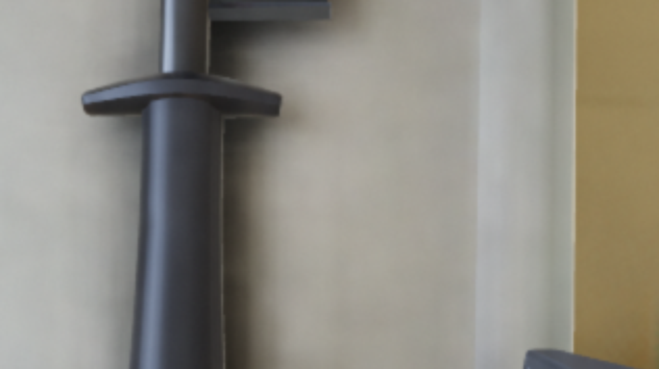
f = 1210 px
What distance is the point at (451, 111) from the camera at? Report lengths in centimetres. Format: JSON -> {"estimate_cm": 14.7}
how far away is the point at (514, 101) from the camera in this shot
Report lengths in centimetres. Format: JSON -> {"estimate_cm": 14.7}
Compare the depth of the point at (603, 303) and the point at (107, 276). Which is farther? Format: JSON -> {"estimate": "point at (603, 303)"}
